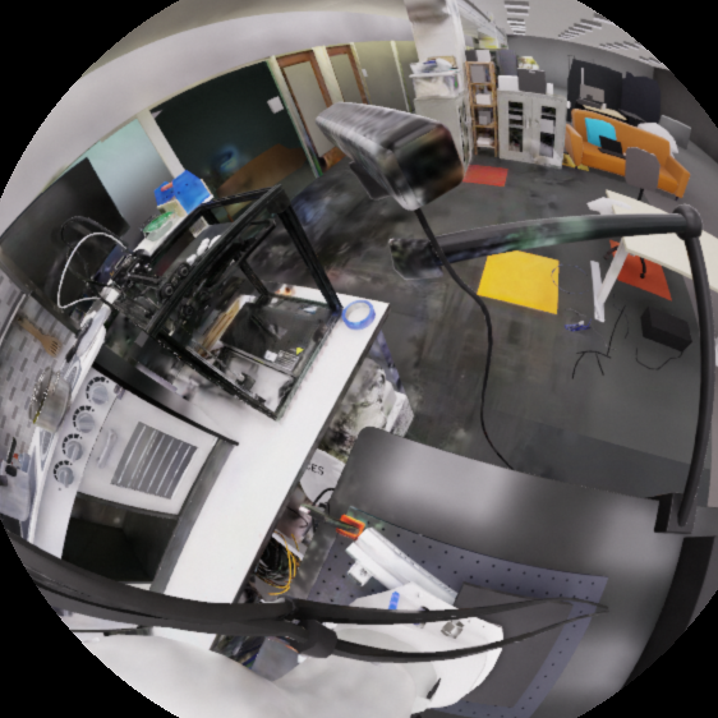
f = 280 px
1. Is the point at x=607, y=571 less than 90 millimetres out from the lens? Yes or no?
No.
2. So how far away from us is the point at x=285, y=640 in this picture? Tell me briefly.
Around 289 millimetres.
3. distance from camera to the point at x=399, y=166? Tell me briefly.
81 millimetres, roughly.
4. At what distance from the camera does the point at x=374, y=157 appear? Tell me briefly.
84 millimetres.
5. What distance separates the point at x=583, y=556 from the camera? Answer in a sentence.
It's roughly 258 millimetres from the lens.
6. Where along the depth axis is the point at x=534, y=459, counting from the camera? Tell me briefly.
Maybe 1242 millimetres.
